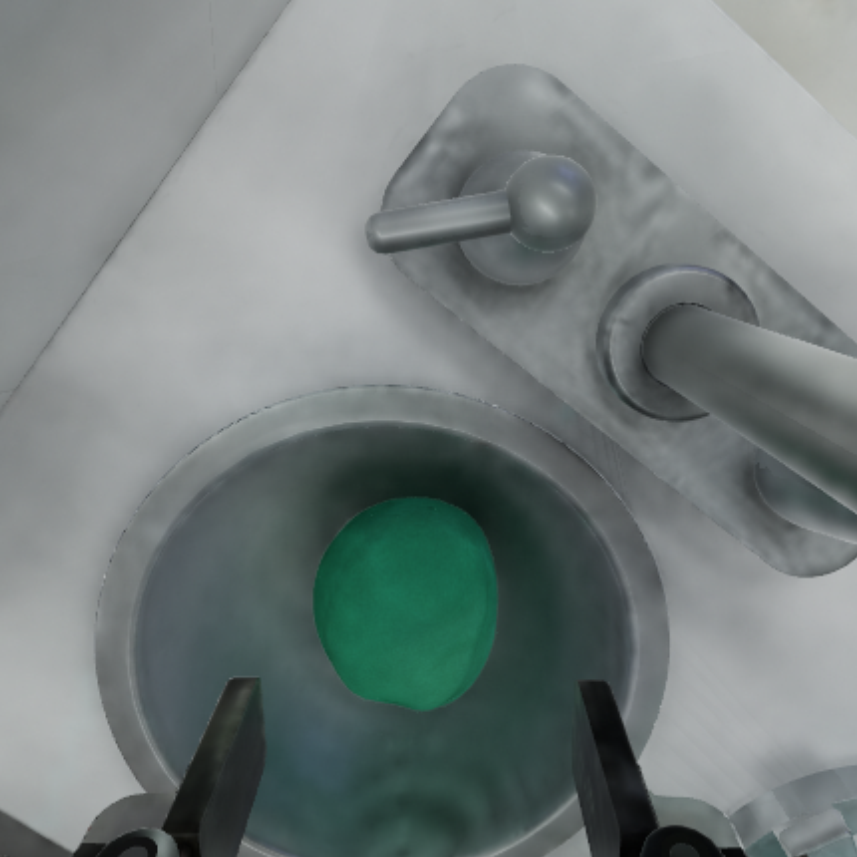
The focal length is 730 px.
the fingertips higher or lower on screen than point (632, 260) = lower
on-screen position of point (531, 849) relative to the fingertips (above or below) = below
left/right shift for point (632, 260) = right: 2.0 inches
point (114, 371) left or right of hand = left
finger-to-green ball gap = 2.4 inches
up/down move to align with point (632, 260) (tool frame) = up: 3.5 inches
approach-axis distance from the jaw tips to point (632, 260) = 1.9 inches
